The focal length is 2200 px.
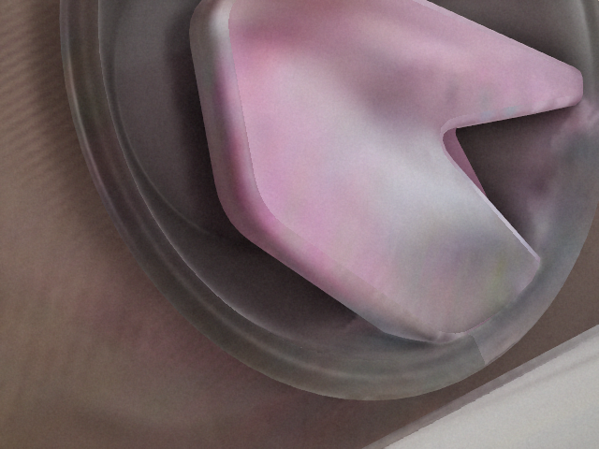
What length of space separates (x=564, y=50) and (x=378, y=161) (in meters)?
0.083

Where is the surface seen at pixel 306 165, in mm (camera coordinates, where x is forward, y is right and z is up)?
(523, 2, 14)

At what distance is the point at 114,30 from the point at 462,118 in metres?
0.091

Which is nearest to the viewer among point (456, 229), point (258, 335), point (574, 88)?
point (258, 335)

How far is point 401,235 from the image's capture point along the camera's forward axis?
537 mm

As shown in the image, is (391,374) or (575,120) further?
(575,120)

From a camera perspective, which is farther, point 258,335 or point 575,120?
point 575,120

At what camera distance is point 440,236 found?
0.543 meters

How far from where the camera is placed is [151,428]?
55.1 centimetres

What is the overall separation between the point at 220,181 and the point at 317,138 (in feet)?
0.083

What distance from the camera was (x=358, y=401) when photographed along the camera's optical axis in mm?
591

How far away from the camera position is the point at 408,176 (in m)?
0.539

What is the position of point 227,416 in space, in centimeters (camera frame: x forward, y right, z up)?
(56.5, -1.8, -5.0)

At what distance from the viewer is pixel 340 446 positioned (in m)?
0.585

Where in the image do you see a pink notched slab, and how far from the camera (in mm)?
[356, 108], 530 mm

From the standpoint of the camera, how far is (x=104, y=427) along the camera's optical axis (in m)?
0.543

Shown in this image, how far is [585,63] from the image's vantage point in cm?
58.6

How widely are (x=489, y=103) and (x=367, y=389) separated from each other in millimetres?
86
